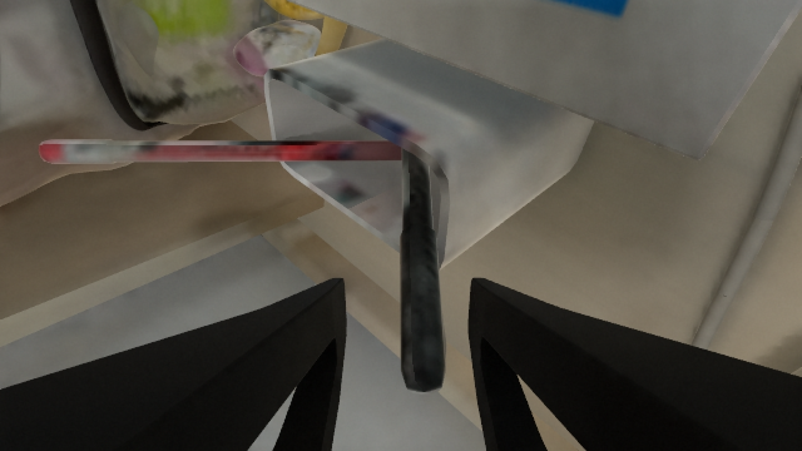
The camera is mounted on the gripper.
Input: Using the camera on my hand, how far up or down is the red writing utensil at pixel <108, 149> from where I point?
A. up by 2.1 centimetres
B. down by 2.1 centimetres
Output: A
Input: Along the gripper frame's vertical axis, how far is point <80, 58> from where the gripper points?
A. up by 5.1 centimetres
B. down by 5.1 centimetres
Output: A
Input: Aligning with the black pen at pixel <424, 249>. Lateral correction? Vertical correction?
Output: right by 0.5 centimetres, up by 0.5 centimetres
